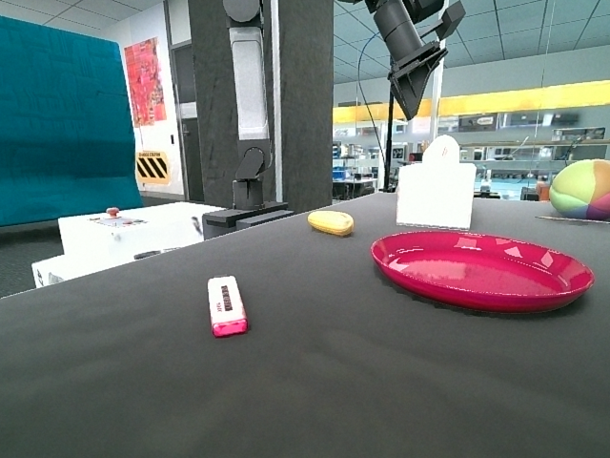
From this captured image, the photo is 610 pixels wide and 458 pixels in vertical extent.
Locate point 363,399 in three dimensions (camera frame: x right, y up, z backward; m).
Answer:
(0.030, -0.086, -0.158)

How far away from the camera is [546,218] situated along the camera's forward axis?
1.880 ft

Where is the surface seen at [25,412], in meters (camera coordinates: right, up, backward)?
(-0.137, -0.090, -0.152)

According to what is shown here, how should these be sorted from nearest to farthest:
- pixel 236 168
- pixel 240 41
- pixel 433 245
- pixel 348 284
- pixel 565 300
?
pixel 565 300 → pixel 348 284 → pixel 433 245 → pixel 240 41 → pixel 236 168

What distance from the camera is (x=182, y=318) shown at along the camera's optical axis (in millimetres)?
238

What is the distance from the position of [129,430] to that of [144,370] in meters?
0.04

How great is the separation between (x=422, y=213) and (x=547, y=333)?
12.65 inches

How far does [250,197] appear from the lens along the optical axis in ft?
2.08

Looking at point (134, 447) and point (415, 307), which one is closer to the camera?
point (134, 447)

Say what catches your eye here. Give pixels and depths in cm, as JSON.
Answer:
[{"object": "magenta plate", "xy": [433, 258], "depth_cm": 35.5}, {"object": "white tissue box", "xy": [429, 201], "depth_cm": 50.9}, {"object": "yellow toy corn cob", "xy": [337, 224], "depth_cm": 45.5}]

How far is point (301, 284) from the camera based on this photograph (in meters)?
0.30

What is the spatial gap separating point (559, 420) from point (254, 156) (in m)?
0.56

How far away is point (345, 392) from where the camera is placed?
162 mm

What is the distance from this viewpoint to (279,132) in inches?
62.46

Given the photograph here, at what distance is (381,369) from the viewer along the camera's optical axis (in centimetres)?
17.9

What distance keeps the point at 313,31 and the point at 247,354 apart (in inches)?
76.26

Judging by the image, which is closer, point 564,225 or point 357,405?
point 357,405

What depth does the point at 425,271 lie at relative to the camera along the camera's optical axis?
31.5cm
